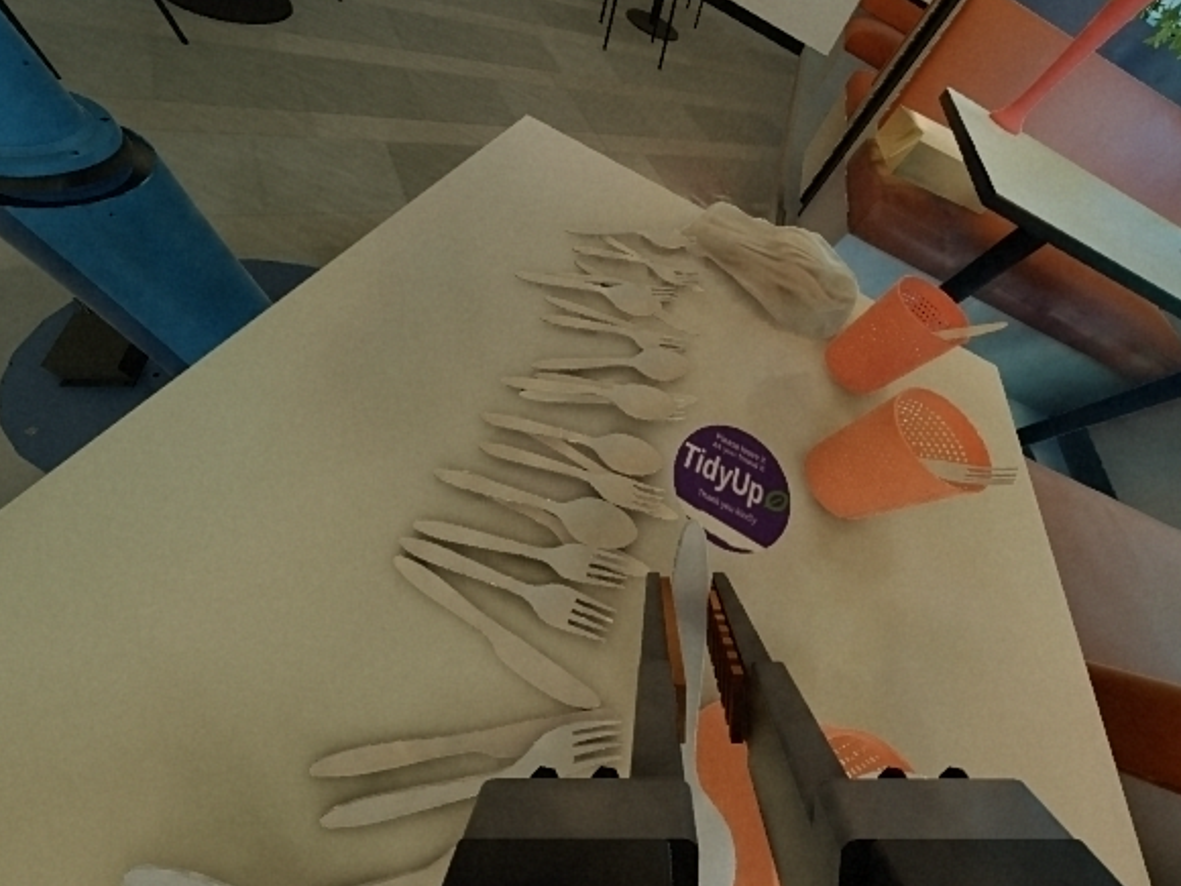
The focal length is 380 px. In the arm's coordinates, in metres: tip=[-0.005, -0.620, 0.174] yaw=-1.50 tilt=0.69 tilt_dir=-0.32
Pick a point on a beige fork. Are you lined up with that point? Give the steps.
Beige fork: pixel (550, 754)
Going straight down, the gripper lands at: (582, 608)
Gap right in the image ≈ -0.013 m
Gap up in the image ≈ -0.073 m
Image right, in the arm's axes = (cos(yaw), sin(yaw)) = (cos(-1.50), sin(-1.50)) = (0.071, -0.997)
Image up, in the arm's axes = (-sin(yaw), cos(yaw)) = (0.997, 0.071)
Move = gap right · image right + gap up · image up = -0.013 · (0.071, -0.997) + (-0.073) · (0.997, 0.071) = (-0.074, 0.008) m
New position = tip + move = (-0.005, -0.620) + (-0.074, 0.008) = (-0.079, -0.612) m
Length of the move = √((-0.074)² + 0.008²) = 0.074 m
Lined up (within 0.02 m)? 0.074 ≥ 0.02, so no
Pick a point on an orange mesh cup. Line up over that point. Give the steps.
Orange mesh cup: pixel (876, 322)
Going straight down, the gripper lands at: (582, 608)
Gap right in the image ≈ 0.279 m
Gap up in the image ≈ 0.266 m
Image right, in the arm's axes = (cos(yaw), sin(yaw)) = (cos(-1.50), sin(-1.50)) = (0.071, -0.997)
Image up, in the arm's axes = (-sin(yaw), cos(yaw)) = (0.997, 0.071)
Move = gap right · image right + gap up · image up = 0.279 · (0.071, -0.997) + 0.266 · (0.997, 0.071) = (0.285, -0.259) m
New position = tip + move = (-0.005, -0.620) + (0.285, -0.259) = (0.280, -0.879) m
Length of the move = √(0.285² + (-0.259)²) = 0.385 m
Lined up already (within 0.02 m)? 0.385 ≥ 0.02, so no
